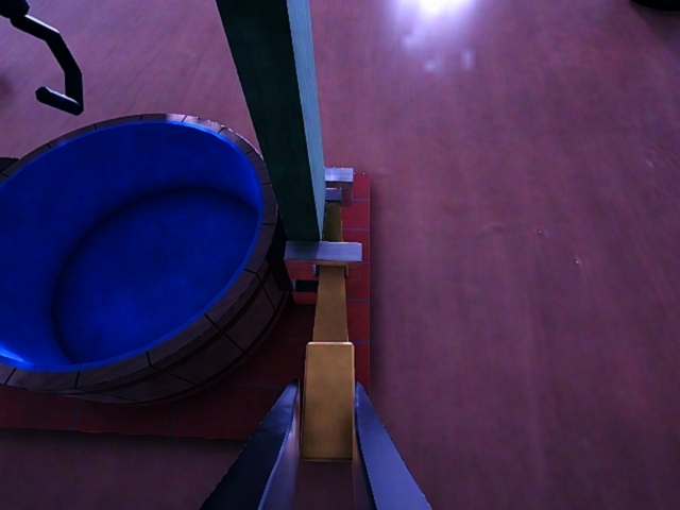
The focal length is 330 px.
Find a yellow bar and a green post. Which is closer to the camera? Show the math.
Yellow bar: pixel (323, 405), depth ≈ 9.5 cm
Green post: pixel (288, 79), depth ≈ 6.7 cm
Compare the depths: 6.7 < 9.5
Answer: green post
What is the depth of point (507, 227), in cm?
19.0
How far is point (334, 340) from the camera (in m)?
0.106
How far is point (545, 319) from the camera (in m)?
0.163
